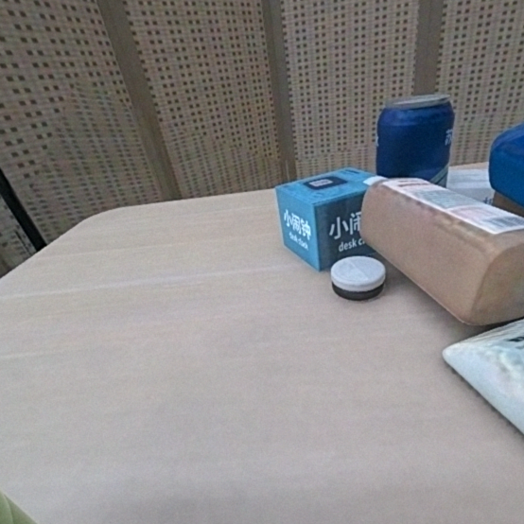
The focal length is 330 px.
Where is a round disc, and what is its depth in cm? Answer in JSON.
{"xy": [364, 286], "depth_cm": 23.9}
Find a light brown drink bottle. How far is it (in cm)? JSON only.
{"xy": [500, 257], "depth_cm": 15.9}
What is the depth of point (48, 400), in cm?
20.3
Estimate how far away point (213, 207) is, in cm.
48.6
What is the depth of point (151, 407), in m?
0.189
